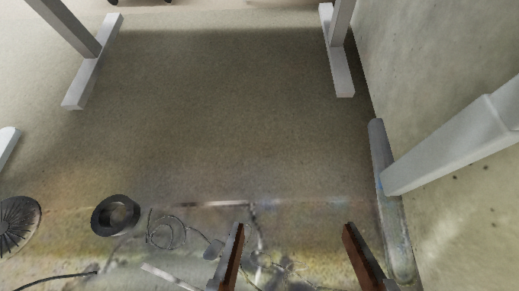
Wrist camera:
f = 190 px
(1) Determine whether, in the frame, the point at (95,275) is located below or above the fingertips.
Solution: below
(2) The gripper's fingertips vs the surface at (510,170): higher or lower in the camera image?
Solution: lower
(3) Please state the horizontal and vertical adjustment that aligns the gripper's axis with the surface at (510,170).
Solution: right by 39.3 centimetres, then down by 3.9 centimetres
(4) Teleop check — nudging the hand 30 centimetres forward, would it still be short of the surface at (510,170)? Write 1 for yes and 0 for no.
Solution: 0
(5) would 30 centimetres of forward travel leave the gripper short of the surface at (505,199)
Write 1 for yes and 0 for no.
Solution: 0
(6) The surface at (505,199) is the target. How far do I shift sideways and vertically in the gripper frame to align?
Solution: right by 39.5 centimetres, then down by 8.9 centimetres
